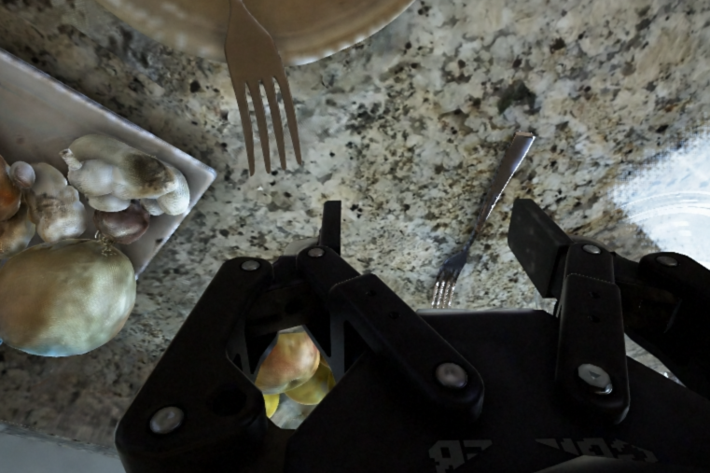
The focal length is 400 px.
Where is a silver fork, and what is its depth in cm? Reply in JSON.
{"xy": [505, 165], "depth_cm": 33.3}
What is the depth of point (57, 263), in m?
0.281
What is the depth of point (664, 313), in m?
0.114
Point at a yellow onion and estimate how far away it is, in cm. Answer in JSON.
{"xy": [99, 290], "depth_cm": 28.9}
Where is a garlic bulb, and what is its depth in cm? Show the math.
Location: (118, 171)
Edges: (110, 211), (136, 149)
Size in the image = √((136 − 110)² + (211 − 149)²) = 67 px
Real size ≈ 4.7 cm
Depth = focal length × real size ÷ size in the image = 400 × 4.7 ÷ 67 = 28.1 cm
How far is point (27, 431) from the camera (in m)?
0.356
